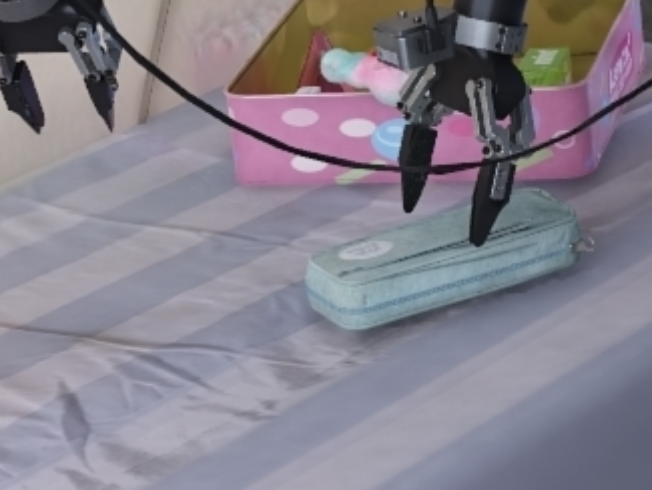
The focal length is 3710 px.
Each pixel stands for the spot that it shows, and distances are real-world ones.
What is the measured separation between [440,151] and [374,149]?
1.97 inches

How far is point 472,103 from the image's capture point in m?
2.459

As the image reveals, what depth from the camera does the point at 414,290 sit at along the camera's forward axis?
247.9cm

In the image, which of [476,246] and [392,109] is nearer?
[476,246]

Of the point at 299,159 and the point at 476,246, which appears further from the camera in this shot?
the point at 299,159

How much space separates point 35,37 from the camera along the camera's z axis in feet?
7.863

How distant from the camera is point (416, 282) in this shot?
2478 millimetres

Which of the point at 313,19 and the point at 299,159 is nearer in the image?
the point at 299,159

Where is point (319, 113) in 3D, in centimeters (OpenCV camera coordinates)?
(-0.4, -9.7, 274.2)

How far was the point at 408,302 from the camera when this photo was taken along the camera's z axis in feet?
8.136

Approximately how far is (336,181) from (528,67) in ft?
0.682

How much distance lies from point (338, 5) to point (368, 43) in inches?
1.57

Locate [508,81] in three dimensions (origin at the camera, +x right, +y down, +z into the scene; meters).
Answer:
(0.121, -0.108, 2.455)

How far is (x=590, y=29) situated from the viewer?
2.977 m

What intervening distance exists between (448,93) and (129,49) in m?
0.481

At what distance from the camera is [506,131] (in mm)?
2465

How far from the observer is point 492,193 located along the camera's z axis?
2454 mm
